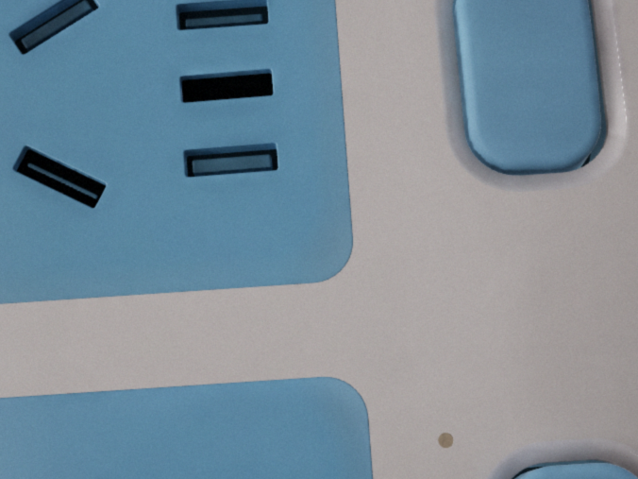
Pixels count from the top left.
The picture puts pixel <234, 150> at a depth of 4.1 inches.
From where the picture was taken, pixel <292, 294> is about 3.9 inches away.
The distance from pixel <234, 150> to pixel <313, 258> is 0.5 inches.
